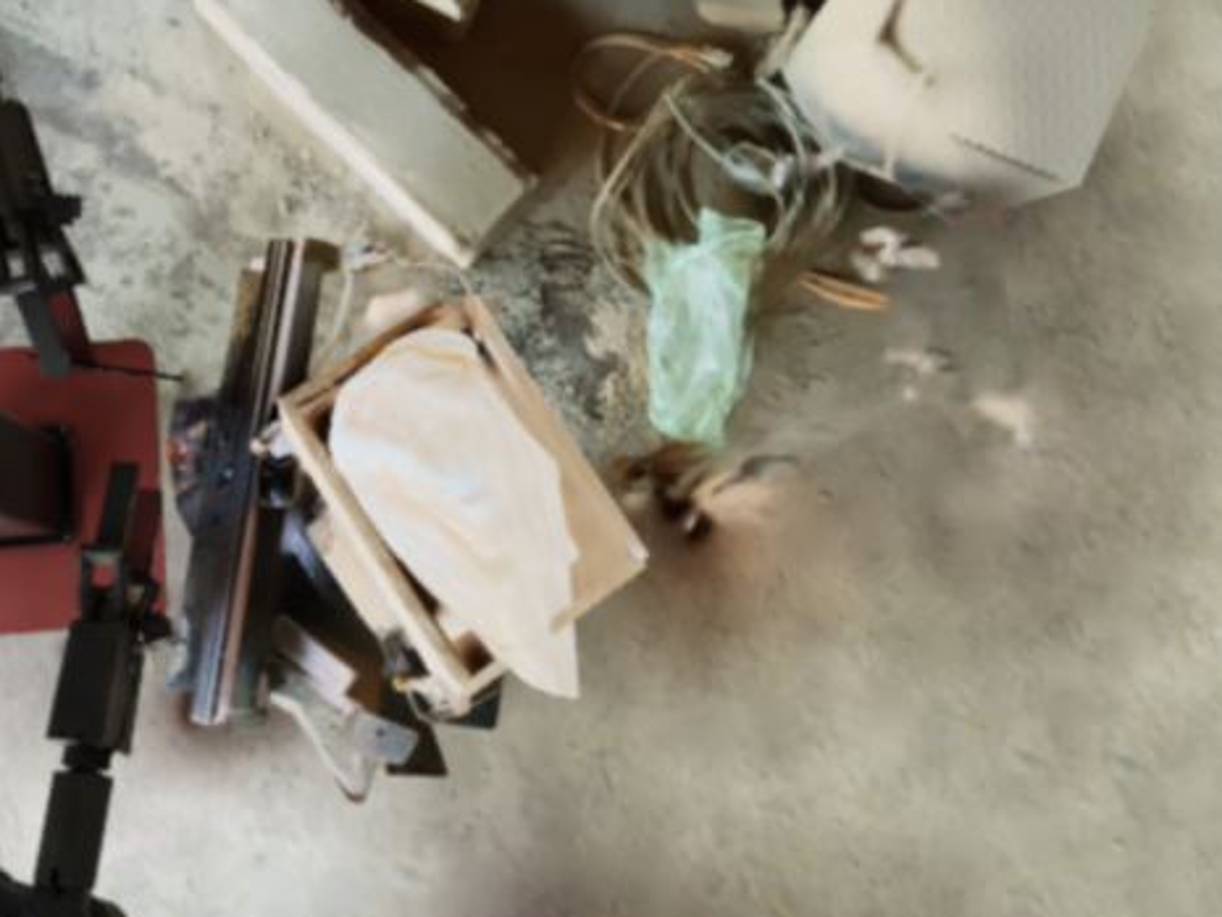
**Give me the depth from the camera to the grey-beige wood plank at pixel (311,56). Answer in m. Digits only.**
2.43

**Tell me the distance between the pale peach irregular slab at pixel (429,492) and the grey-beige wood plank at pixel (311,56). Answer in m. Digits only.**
1.50

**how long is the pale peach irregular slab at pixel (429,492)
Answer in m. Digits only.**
0.29

